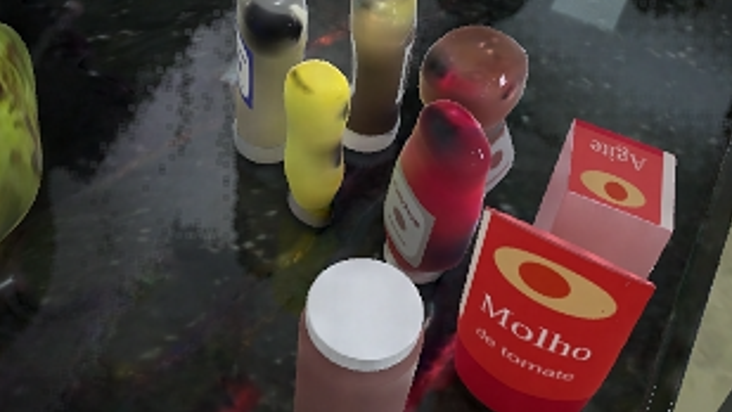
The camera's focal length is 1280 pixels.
Give the depth of the dark sauce bottle at column 382, row 76 relative to the camera. Tell me briefly. The camera is 88.8 cm from the dark sauce bottle at column 382, row 76.
From the camera, how far is the spot at pixel column 669, row 188? Tell me briefly. Estimated at 76.4 cm.
Give me the depth of the spot at pixel column 145, row 53. Tell me briefly. Its depth is about 100.1 cm.
Which one is closer up, the spot at pixel column 122, row 339 or the spot at pixel column 702, row 24? Tell me briefly. The spot at pixel column 122, row 339, by the look of it.
How far back from the lens is the spot at pixel column 117, row 398? Tell me briefly. 83.1 cm from the camera.
Calculate the distance from the spot at pixel column 702, row 24 to the dark sauce bottle at column 382, row 76. Tell me briefly. Best guess: 32.5 cm.
